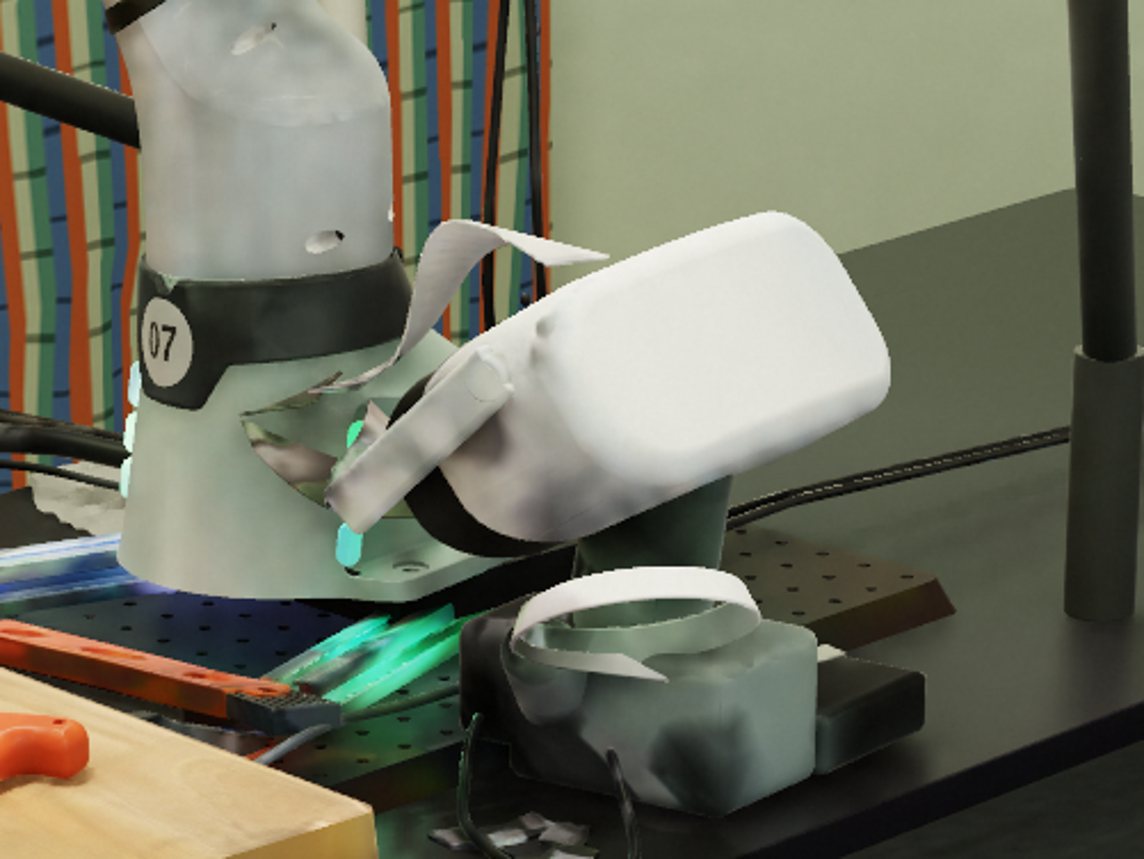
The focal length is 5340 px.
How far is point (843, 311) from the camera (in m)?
2.211
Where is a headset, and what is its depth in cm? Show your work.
Pixel: (747, 295)
Edge pixels: (322, 506), (860, 296)
Size in the image = sqrt((860 - 322)^2 + (506 - 296)^2) = 578 px
Real size: about 24.0 cm
Distance = focal length * real size / size in the image = 5340 * 24.0 / 578 = 221.7 cm
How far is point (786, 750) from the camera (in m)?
2.208
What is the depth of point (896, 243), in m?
3.081
